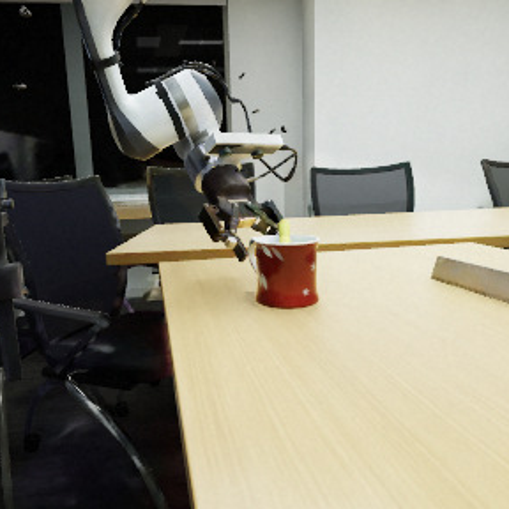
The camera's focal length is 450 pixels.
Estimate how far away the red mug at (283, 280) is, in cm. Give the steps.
Physical size ≈ 8.9 cm
Edge pixels: (283, 243), (283, 309)
Apparent size = 309 − 243 = 66 px
Depth = focal length × physical size / apparent size = 450 × 8.9 / 66 = 60.7 cm
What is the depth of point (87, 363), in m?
1.103
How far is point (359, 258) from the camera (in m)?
0.941
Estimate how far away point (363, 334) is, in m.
0.509
